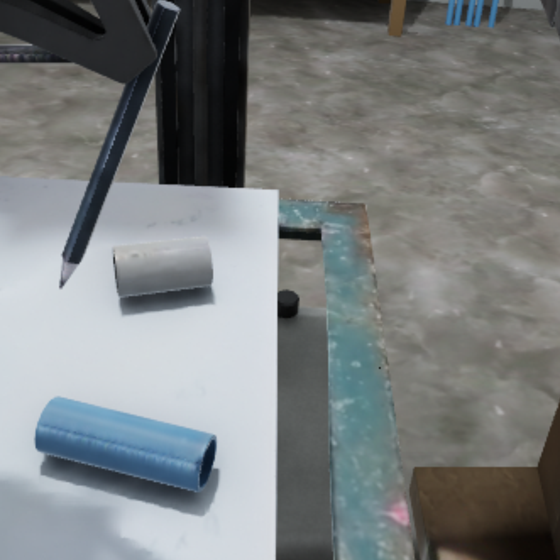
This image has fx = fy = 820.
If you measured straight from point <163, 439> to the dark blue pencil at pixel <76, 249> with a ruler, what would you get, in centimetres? Straight line: 8.9cm.
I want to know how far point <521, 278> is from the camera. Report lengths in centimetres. That's 173.1cm.
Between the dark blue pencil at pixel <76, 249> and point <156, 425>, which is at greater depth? Point <156, 425> is the farther one.
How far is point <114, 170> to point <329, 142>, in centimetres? Straight line: 191.9cm.
